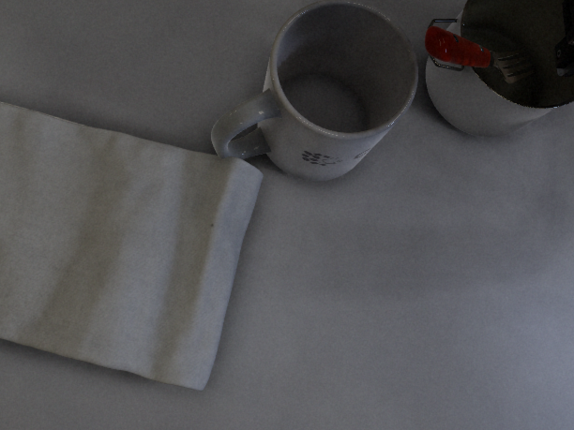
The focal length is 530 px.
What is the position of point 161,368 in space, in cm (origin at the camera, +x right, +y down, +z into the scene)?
(-7.3, 9.0, 31.0)

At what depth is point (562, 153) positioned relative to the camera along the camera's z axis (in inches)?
15.87

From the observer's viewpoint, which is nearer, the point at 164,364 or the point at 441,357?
the point at 164,364

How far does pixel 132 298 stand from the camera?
0.313 metres

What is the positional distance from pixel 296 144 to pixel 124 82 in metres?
0.144

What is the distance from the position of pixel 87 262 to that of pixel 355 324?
17.8cm

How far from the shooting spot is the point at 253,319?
1.162ft

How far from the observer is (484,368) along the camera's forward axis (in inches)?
14.48

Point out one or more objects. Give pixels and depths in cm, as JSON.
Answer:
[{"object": "red-handled utensil", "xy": [444, 48], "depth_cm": 25.6}, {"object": "white mug", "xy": [351, 92], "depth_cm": 38.4}, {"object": "white cloth", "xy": [69, 252], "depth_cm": 32.7}]

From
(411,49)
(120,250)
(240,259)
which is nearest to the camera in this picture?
(411,49)

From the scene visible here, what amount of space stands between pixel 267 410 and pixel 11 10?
0.327m

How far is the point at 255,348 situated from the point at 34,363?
14.0 centimetres

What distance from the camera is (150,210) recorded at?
1.060 feet

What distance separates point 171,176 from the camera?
1.106ft

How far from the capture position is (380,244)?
374 millimetres

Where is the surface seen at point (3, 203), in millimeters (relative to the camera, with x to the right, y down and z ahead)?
(-177, -7, 329)

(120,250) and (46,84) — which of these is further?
(46,84)

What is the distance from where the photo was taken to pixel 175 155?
1.126ft
